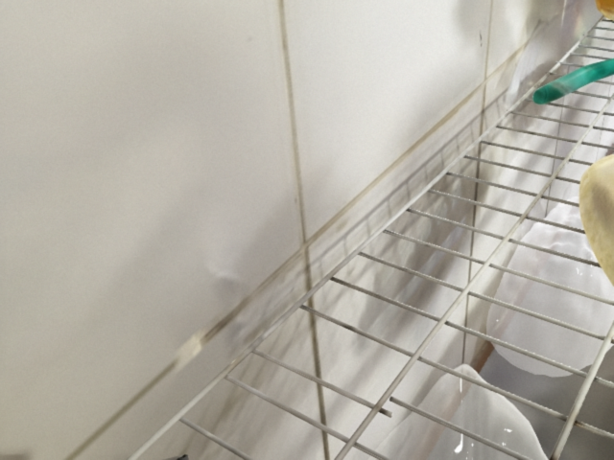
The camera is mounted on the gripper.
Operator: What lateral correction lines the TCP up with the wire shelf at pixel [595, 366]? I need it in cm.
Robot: right 15.2 centimetres
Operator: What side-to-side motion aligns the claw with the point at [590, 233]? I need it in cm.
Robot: right 18.4 centimetres
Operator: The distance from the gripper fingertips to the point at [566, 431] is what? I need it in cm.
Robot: 15.1 centimetres
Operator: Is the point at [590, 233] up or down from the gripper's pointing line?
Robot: up
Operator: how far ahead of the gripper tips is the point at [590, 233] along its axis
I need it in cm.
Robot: 19.0 centimetres
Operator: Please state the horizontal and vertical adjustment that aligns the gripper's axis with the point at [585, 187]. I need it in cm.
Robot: right 18.7 centimetres, up 12.1 centimetres
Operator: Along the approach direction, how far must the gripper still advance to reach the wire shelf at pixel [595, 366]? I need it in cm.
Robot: 11.7 centimetres
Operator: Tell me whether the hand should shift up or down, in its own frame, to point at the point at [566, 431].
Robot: down
